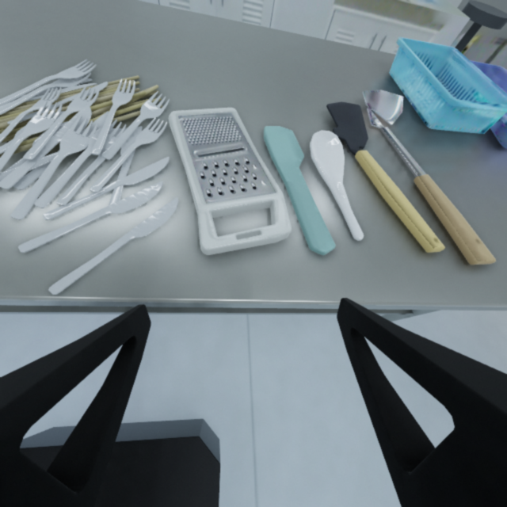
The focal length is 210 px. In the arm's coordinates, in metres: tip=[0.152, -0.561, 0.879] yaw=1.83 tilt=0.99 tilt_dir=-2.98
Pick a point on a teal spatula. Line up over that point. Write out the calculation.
Teal spatula: pixel (276, 141)
Spot straight below the gripper: (220, 355)
Gap right in the image ≈ 0.070 m
Gap up in the image ≈ 0.290 m
Image right, in the arm's axes = (cos(yaw), sin(yaw)) = (cos(1.83), sin(1.83)) = (-0.256, 0.967)
Image up, in the arm's axes = (-sin(yaw), cos(yaw)) = (-0.967, -0.256)
Move = gap right × image right + gap up × image up = 0.070 × (-0.256, 0.967) + 0.290 × (-0.967, -0.256) = (-0.298, -0.007) m
New position = tip + move = (0.152, -0.561) + (-0.298, -0.007) = (-0.146, -0.568) m
Distance to move = √((-0.298)² + (-0.007)²) = 0.298 m
Already lined up (within 0.02 m)? 0.298 ≥ 0.02, so no
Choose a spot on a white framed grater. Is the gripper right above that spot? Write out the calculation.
White framed grater: pixel (240, 172)
Spot straight below the gripper: (220, 355)
Gap right in the image ≈ 0.009 m
Gap up in the image ≈ 0.207 m
Image right, in the arm's axes = (cos(yaw), sin(yaw)) = (cos(1.83), sin(1.83)) = (-0.256, 0.967)
Image up, in the arm's axes = (-sin(yaw), cos(yaw)) = (-0.967, -0.256)
Move = gap right × image right + gap up × image up = 0.009 × (-0.256, 0.967) + 0.207 × (-0.967, -0.256) = (-0.202, -0.044) m
New position = tip + move = (0.152, -0.561) + (-0.202, -0.044) = (-0.050, -0.605) m
Distance to move = √((-0.202)² + (-0.044)²) = 0.207 m
Lined up (within 0.02 m)? 0.207 ≥ 0.02, so no
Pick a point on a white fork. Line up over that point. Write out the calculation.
White fork: pixel (116, 100)
Spot straight below the gripper: (220, 355)
Gap right in the image ≈ -0.175 m
Gap up in the image ≈ 0.334 m
Image right, in the arm's axes = (cos(yaw), sin(yaw)) = (cos(1.83), sin(1.83)) = (-0.256, 0.967)
Image up, in the arm's axes = (-sin(yaw), cos(yaw)) = (-0.967, -0.256)
Move = gap right × image right + gap up × image up = -0.175 × (-0.256, 0.967) + 0.334 × (-0.967, -0.256) = (-0.278, -0.255) m
New position = tip + move = (0.152, -0.561) + (-0.278, -0.255) = (-0.126, -0.816) m
Distance to move = √((-0.278)² + (-0.255)²) = 0.377 m
Already lined up (within 0.02 m)? 0.377 ≥ 0.02, so no
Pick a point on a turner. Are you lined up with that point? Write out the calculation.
Turner: pixel (357, 130)
Spot straight below the gripper: (220, 355)
Gap right in the image ≈ 0.229 m
Gap up in the image ≈ 0.347 m
Image right, in the arm's axes = (cos(yaw), sin(yaw)) = (cos(1.83), sin(1.83)) = (-0.256, 0.967)
Image up, in the arm's axes = (-sin(yaw), cos(yaw)) = (-0.967, -0.256)
Move = gap right × image right + gap up × image up = 0.229 × (-0.256, 0.967) + 0.347 × (-0.967, -0.256) = (-0.394, 0.133) m
New position = tip + move = (0.152, -0.561) + (-0.394, 0.133) = (-0.242, -0.428) m
Distance to move = √((-0.394)² + 0.133²) = 0.416 m
Lined up (within 0.02 m)? 0.416 ≥ 0.02, so no
